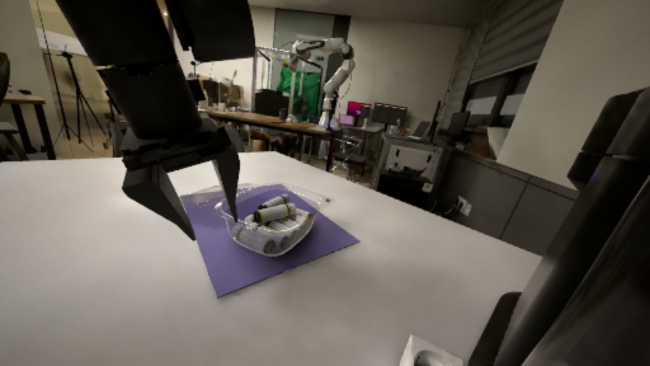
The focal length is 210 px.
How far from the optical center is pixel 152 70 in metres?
0.162

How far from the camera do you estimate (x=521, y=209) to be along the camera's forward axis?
135.1 cm

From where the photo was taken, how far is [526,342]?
17.3 centimetres

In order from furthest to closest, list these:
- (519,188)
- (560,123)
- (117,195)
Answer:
1. (519,188)
2. (560,123)
3. (117,195)

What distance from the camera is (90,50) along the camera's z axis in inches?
5.80

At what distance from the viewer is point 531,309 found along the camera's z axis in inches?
7.10

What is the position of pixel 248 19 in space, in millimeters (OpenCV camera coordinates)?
(-63, -133, 172)

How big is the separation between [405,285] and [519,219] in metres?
1.509

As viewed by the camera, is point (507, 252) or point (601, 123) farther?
point (507, 252)

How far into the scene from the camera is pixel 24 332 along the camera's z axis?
19.6 cm

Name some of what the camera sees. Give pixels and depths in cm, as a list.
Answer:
- white bottle (268, 216): 37.7 cm

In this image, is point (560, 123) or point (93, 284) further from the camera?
point (560, 123)

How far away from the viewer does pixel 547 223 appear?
1.153 meters

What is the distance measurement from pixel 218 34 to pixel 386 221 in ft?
1.567

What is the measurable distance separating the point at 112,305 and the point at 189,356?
0.115 meters

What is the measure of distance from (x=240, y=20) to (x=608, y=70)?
5.554 feet

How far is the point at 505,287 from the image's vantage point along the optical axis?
0.357m

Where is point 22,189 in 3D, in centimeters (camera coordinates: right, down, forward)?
(-59.4, 1.4, 41.5)
